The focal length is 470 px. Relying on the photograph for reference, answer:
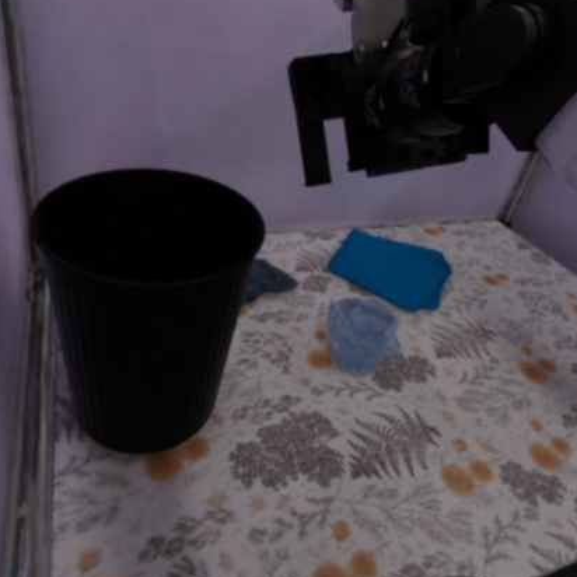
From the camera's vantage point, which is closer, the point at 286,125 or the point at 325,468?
the point at 325,468

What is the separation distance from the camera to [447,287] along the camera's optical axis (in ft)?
3.240

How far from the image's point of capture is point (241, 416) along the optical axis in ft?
2.125

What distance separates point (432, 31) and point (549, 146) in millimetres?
116

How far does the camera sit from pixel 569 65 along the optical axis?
0.181 m

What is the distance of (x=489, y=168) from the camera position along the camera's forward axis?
1.224 m

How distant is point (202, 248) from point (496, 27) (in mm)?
479

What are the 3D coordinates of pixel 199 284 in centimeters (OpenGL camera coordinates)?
(-8.0, 0.5, -42.1)

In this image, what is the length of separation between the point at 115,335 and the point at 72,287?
0.060 meters

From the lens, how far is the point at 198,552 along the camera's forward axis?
20.17 inches

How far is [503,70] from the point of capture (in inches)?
7.54

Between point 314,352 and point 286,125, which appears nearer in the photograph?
point 314,352

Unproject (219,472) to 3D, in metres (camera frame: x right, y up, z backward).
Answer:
(-0.083, -0.212, -0.582)

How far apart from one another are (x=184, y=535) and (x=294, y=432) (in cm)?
18.4

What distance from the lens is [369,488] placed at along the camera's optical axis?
23.87 inches

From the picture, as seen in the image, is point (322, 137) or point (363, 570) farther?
point (363, 570)

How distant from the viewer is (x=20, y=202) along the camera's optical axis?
782 millimetres
